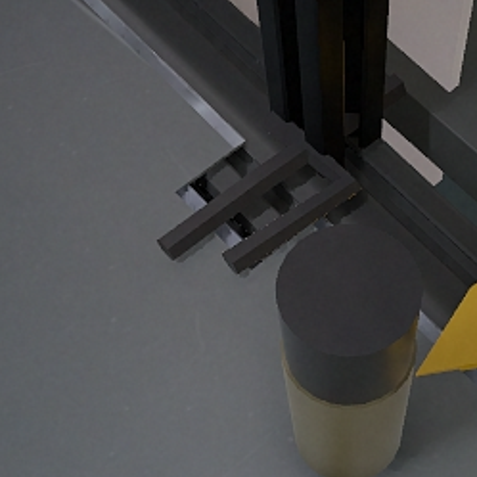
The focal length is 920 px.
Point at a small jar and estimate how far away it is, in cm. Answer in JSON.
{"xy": [363, 307], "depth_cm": 19.7}
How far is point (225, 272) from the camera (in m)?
0.314
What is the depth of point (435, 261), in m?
0.323
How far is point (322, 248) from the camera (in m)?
0.202
